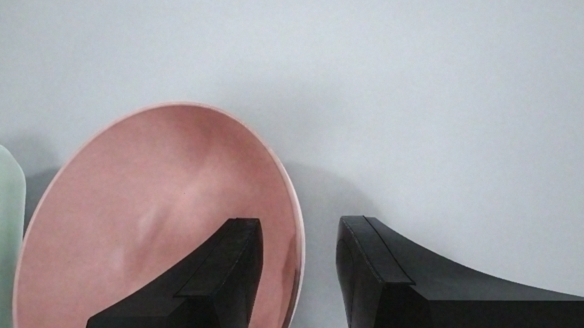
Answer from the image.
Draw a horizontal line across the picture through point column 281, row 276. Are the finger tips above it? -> Yes.
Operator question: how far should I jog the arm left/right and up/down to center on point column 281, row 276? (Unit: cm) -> The offset is 0.9 centimetres left and 2.9 centimetres down.
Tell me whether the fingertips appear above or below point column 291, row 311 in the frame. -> The fingertips appear above point column 291, row 311 in the frame.
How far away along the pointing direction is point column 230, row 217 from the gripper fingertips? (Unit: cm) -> 4.6 centimetres more.
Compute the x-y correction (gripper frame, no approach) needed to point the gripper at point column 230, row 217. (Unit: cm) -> The sideways and vertical offset from the gripper's axis to point column 230, row 217 is 4.1 centimetres left and 1.2 centimetres down.
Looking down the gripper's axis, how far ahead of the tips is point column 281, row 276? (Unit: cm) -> 1.6 centimetres forward.
